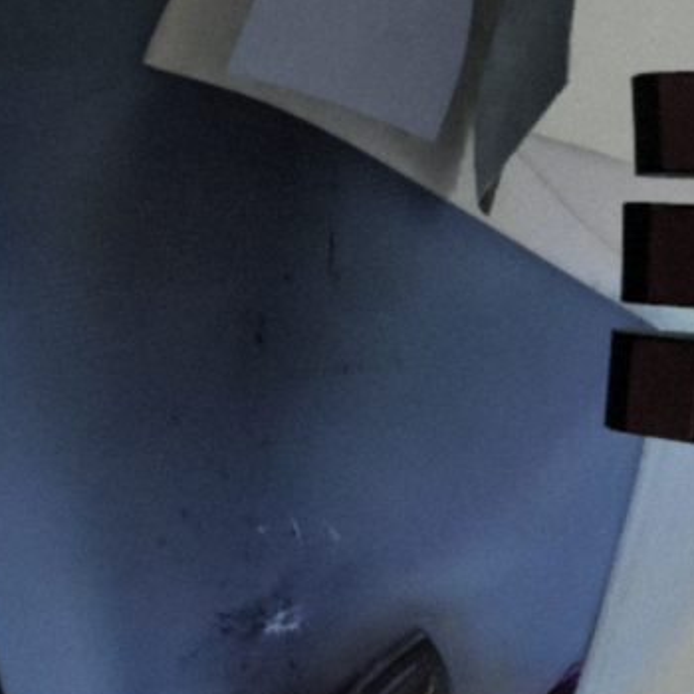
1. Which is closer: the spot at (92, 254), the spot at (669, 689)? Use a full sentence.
Of the spot at (669, 689) and the spot at (92, 254), the one nearer the lens is the spot at (92, 254).
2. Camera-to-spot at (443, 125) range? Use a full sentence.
The depth of the spot at (443, 125) is 9.9 in.
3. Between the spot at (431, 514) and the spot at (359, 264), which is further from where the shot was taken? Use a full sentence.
Depth comparison of the spot at (359, 264) and the spot at (431, 514): the farther is the spot at (431, 514).
